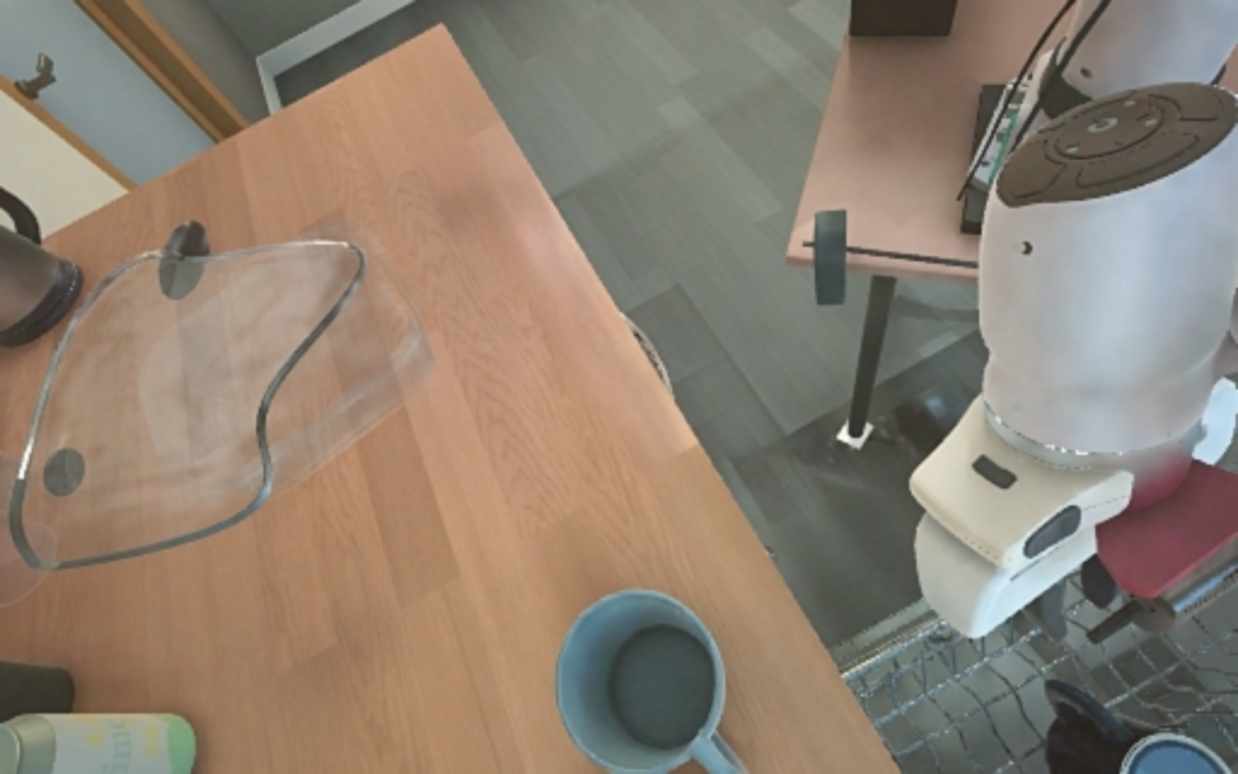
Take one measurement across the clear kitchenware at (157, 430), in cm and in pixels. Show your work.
True size: about 28.4 cm
Edges: (100, 563), (235, 251)
Apparent size = sqrt((235 - 100)^2 + (563 - 251)^2) = 340 px
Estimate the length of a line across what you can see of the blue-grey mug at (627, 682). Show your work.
True size: about 8.9 cm
Edges: (556, 682), (724, 682)
Apparent size = 724 - 556 = 168 px
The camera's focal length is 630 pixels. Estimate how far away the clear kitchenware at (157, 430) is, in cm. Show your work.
Distance = focal length * true size / apparent size = 630 * 28.4 / 340 = 52.6 cm
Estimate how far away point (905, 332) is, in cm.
145.2
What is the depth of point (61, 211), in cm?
98.8
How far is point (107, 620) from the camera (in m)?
0.52
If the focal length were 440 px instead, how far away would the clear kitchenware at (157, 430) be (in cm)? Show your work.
Distance = focal length * true size / apparent size = 440 * 28.4 / 340 = 36.8 cm
